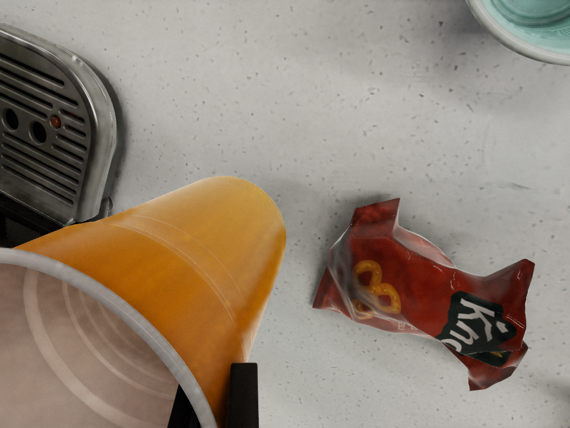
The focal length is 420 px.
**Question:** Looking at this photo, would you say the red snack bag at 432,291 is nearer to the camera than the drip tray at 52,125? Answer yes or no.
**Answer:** Yes.

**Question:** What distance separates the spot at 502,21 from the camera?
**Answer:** The photo places the spot at 502,21 at a depth of 0.173 m.

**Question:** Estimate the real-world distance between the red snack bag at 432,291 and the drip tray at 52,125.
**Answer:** The red snack bag at 432,291 and the drip tray at 52,125 sit about 0.315 m from each other.

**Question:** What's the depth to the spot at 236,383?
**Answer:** Relative to the camera, the spot at 236,383 sits at a depth of 0.102 m.

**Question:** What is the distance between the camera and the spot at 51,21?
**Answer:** Measured from the camera, the spot at 51,21 is 0.358 m away.

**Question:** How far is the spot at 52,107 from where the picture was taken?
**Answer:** From the viewpoint of this photo, the spot at 52,107 is 0.349 m away.

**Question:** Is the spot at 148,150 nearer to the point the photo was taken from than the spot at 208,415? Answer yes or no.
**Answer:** No.

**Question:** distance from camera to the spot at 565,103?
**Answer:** In this image, the depth of the spot at 565,103 is roughly 0.260 m.

